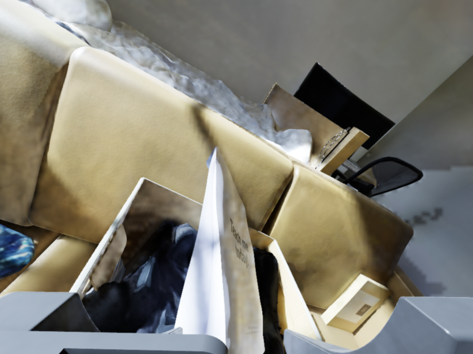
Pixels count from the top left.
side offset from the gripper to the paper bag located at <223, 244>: left: 12 mm
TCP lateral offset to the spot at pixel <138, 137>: left: 211 mm
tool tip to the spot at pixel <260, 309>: 196 mm
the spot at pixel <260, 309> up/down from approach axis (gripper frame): down: 124 mm
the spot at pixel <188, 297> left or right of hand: left
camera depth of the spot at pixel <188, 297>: 196 mm
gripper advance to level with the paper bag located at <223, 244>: 104 mm
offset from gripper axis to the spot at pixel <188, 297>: left: 48 mm; down: 25 mm
